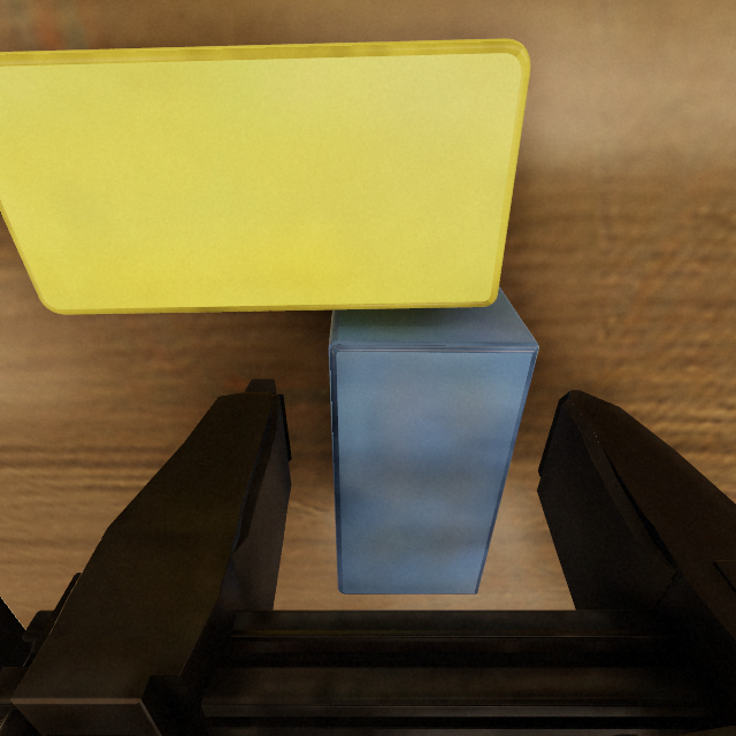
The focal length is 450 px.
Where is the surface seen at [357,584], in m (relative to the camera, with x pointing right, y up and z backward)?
(-0.002, -0.044, -0.092)

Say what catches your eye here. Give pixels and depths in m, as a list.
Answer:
- blue rectangular block (399, 481): 0.076 m
- yellow rectangular block (388, 217): 0.054 m

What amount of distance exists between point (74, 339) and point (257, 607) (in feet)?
0.225

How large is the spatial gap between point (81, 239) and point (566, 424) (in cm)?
7.9

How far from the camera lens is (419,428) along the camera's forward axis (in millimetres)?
70

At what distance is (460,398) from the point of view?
6.7 cm

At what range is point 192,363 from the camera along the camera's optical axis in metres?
0.099

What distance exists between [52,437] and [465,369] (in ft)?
0.337

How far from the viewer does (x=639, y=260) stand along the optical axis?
87 millimetres

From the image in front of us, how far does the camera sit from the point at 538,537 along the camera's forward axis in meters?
0.132

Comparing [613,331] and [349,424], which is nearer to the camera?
[349,424]

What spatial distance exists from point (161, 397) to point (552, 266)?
8.9 cm

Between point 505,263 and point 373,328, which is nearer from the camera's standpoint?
point 373,328

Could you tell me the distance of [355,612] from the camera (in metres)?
0.056

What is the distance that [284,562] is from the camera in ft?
0.453

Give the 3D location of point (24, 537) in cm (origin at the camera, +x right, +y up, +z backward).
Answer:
(-9.9, -4.9, -13.1)

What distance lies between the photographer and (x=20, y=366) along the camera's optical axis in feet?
0.325

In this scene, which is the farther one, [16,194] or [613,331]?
[613,331]
